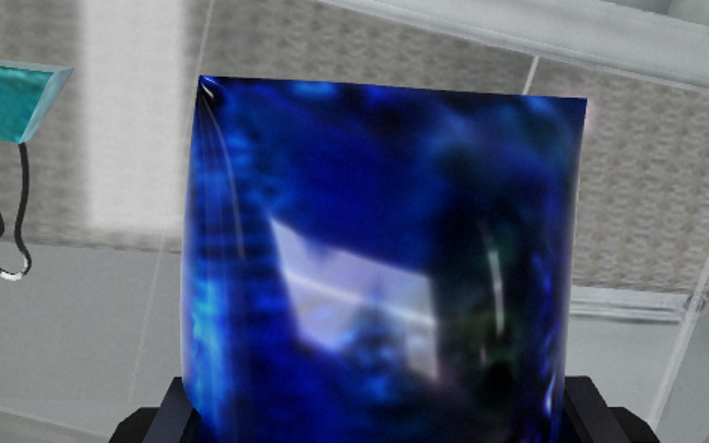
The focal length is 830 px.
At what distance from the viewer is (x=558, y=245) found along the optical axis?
11.1 cm

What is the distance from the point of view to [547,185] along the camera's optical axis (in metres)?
0.111

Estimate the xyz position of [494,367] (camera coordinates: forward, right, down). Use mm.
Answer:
(104, 18, 18)

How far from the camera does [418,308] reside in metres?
0.104

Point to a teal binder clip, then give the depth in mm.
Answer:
(0, 84), 180 mm

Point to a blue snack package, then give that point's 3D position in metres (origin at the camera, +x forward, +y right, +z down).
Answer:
[355, 230], at (0.106, 0.000, 0.001)

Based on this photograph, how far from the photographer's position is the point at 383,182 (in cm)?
10.8

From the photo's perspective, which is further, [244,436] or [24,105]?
[24,105]

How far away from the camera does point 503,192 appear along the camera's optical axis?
0.108 meters

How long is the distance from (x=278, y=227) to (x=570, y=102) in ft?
0.155

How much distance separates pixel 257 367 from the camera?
0.110 m

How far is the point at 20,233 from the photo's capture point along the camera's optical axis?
0.201 meters

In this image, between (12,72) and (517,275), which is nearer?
(517,275)

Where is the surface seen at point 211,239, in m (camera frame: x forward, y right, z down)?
(0.111, -0.019, 0.002)

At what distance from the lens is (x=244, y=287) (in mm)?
108

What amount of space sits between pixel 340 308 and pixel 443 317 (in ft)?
0.043

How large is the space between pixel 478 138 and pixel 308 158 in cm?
2.3
